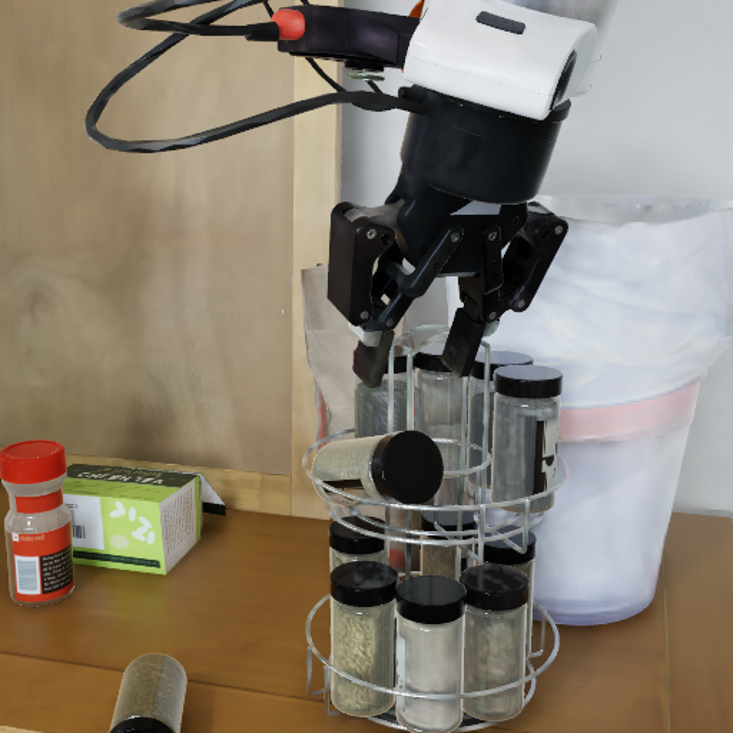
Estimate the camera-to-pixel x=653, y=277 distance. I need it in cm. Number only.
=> 67.2
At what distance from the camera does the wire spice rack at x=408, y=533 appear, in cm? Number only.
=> 60.6
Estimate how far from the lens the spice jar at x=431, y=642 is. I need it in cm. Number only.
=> 59.4
